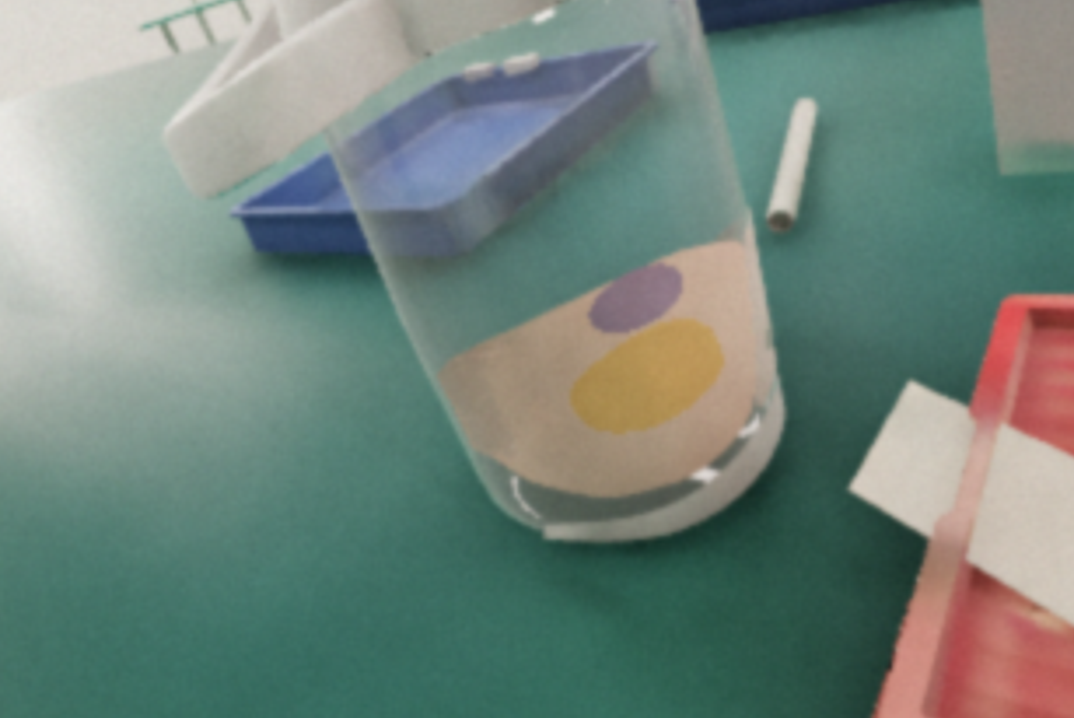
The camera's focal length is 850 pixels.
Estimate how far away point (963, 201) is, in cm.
26.4
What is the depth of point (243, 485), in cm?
26.2
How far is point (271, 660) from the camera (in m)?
0.194
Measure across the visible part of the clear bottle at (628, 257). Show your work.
Physical size ≈ 7.4 cm
Opposite edges: (417, 347), (748, 207)
Apparent size = √((748 − 417)² + (347 − 207)²) = 359 px
